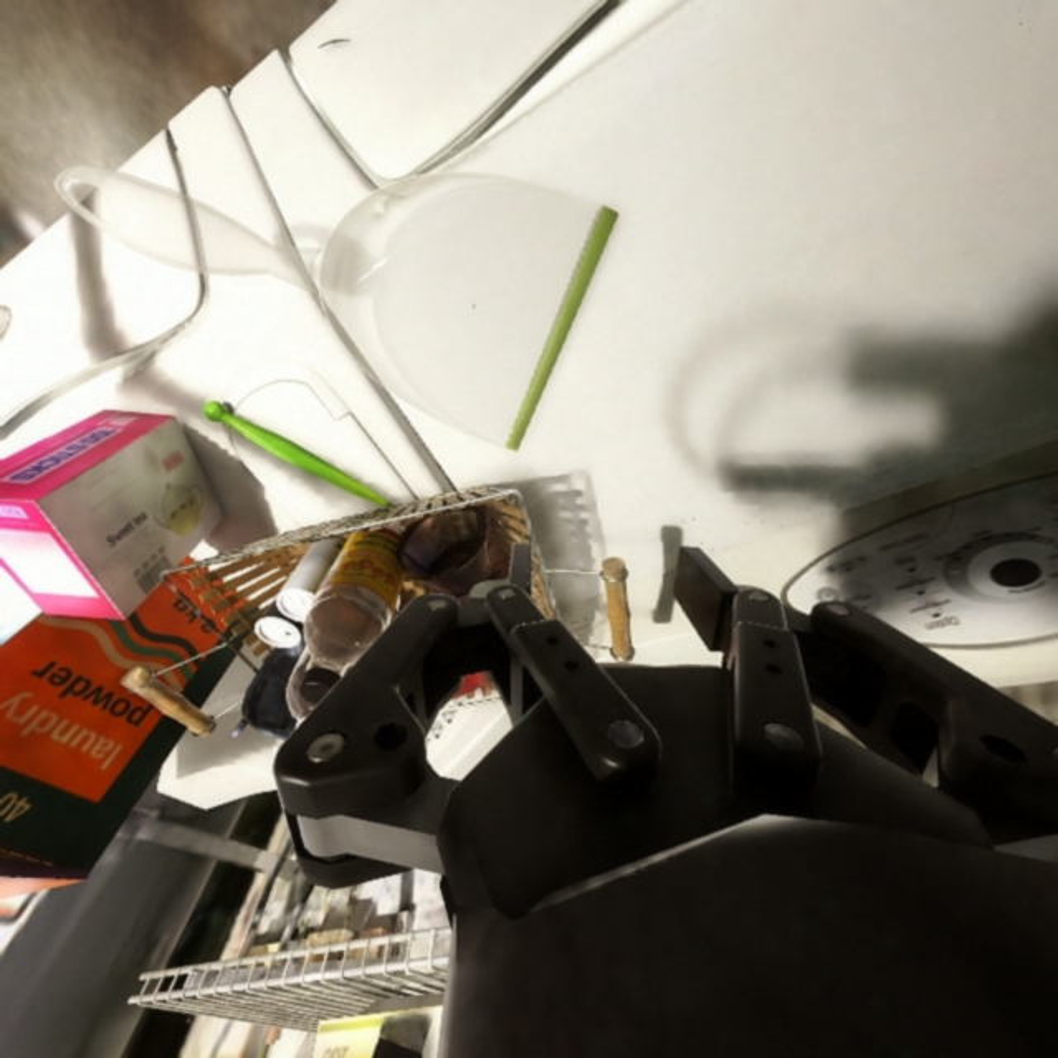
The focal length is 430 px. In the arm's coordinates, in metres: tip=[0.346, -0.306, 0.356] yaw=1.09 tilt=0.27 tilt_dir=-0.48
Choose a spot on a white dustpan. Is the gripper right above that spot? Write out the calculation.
White dustpan: pixel (390, 266)
Where the gripper would land: (566, 369)
Error right in the picture ≈ -0.141 m
Error up in the picture ≈ 0.075 m
Picture right, in the arm's axes = (cos(yaw), sin(yaw)) = (cos(1.09), sin(1.09)) = (0.462, 0.887)
Picture up, in the arm's axes = (-sin(yaw), cos(yaw)) = (-0.887, 0.462)
Move = error right × picture right + error up × picture up = -0.141 × (0.462, 0.887) + 0.075 × (-0.887, 0.462) = (-0.132, -0.090) m
Target = tip + move = (0.346, -0.306) + (-0.132, -0.090) = (0.214, -0.396) m
Length of the move = √((-0.132)² + (-0.090)²) = 0.160 m
Lined up (within 0.02 m)? 0.160 ≥ 0.02, so no
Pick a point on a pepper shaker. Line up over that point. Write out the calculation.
Pepper shaker: pixel (281, 633)
Where the gripper would land: (566, 369)
Error right in the picture ≈ -0.266 m
Error up in the picture ≈ -0.219 m
Picture right, in the arm's axes = (cos(yaw), sin(yaw)) = (cos(1.09), sin(1.09)) = (0.462, 0.887)
Picture up, in the arm's axes = (-sin(yaw), cos(yaw)) = (-0.887, 0.462)
Move = error right × picture right + error up × picture up = -0.266 × (0.462, 0.887) + (-0.219) × (-0.887, 0.462) = (0.071, -0.337) m
Target = tip + move = (0.346, -0.306) + (0.071, -0.337) = (0.417, -0.643) m
Length of the move = √(0.071² + (-0.337)²) = 0.344 m
Already lined up (within 0.02 m)? 0.344 ≥ 0.02, so no
